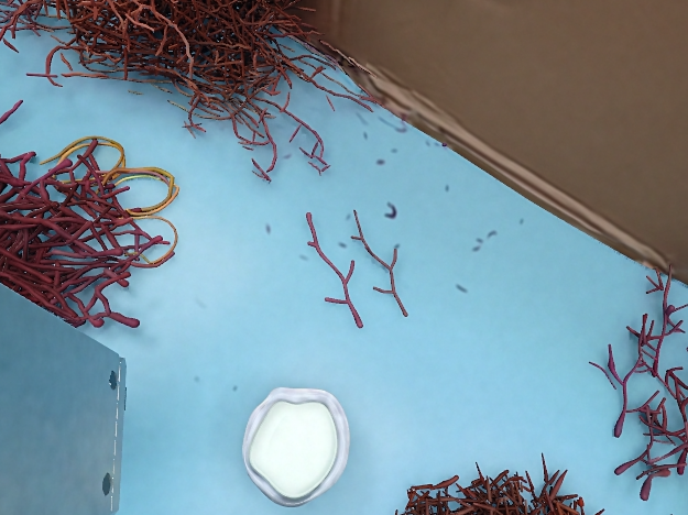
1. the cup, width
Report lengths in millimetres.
54
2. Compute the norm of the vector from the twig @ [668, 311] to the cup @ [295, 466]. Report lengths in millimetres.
291
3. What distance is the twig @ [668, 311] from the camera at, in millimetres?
329
